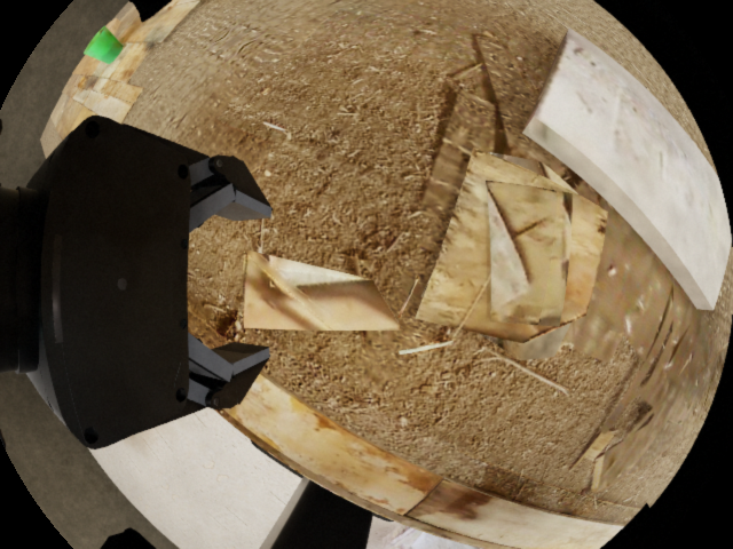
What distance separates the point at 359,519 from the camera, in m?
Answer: 0.371 m
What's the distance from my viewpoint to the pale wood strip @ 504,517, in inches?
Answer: 7.1 in
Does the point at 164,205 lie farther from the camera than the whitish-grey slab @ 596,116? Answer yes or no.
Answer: no
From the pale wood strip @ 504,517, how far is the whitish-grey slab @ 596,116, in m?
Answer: 0.393 m
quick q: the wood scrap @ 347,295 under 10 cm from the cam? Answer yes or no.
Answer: no
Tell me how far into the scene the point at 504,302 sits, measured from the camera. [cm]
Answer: 18.5 cm
